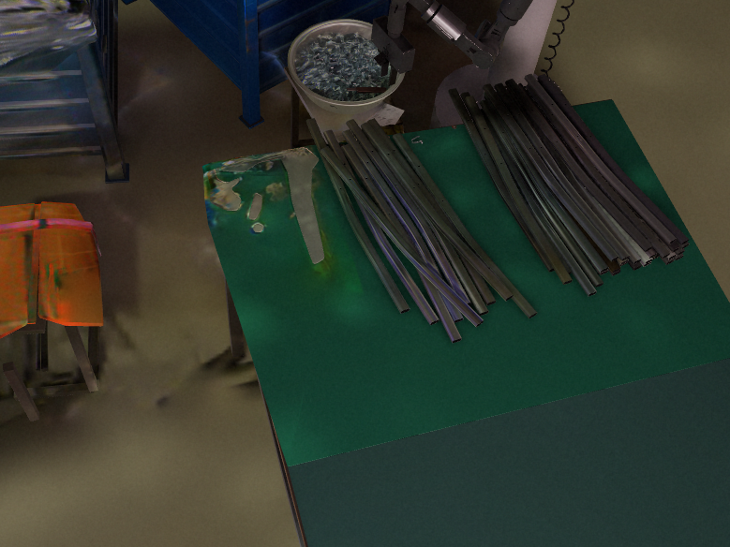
estimated depth of pixel [25, 90]: 3.1 metres
Distance (the grey metal bar at [432, 246], the large round container at [364, 31]): 0.9 metres
nearer item, the large round container at [364, 31] vs the grey metal bar at [432, 246]: The grey metal bar
pixel [682, 358] z-depth: 2.4 metres
pixel [302, 383] to pixel [374, 524] dist: 0.4 metres
camera-to-pixel [612, 406] distance: 2.3 metres
